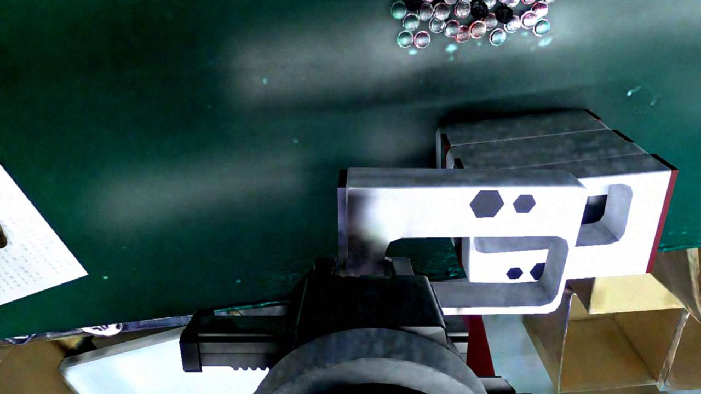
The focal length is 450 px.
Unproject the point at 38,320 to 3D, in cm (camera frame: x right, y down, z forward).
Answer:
(-27.2, 10.8, 38.9)

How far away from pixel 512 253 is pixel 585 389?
1.257 m

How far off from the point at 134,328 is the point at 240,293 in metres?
0.569

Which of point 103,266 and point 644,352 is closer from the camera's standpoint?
point 103,266

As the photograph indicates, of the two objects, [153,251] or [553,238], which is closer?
[553,238]

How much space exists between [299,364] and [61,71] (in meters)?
0.280

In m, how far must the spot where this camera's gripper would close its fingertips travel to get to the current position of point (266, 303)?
0.197

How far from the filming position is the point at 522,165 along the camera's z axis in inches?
9.47

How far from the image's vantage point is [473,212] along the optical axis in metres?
0.183

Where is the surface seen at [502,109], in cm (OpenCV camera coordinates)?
(10.2, -5.9, 30.0)

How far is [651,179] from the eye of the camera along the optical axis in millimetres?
222

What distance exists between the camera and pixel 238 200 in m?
0.332

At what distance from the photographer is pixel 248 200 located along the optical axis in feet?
1.090

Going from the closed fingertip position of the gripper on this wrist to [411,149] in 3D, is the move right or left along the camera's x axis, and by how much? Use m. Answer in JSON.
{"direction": "right", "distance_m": 0.038}

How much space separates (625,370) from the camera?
128.8cm

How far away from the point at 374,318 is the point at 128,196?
0.281m

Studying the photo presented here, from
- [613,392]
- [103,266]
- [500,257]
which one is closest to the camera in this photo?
[500,257]

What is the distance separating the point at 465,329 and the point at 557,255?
0.101 metres

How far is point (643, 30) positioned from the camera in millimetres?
276

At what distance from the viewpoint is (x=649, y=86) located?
294 mm

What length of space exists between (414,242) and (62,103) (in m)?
0.266

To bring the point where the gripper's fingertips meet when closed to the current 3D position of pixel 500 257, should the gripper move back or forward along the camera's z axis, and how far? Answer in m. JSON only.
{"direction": "forward", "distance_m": 0.037}

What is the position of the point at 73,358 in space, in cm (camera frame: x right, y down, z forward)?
(-57.1, 33.2, 92.3)

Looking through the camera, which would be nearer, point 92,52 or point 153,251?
point 92,52

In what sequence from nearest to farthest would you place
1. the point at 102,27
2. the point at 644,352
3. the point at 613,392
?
1. the point at 102,27
2. the point at 644,352
3. the point at 613,392

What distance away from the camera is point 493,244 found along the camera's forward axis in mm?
254

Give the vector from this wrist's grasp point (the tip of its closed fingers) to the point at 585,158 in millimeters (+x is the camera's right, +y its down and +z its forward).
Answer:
(121, -51, 27)
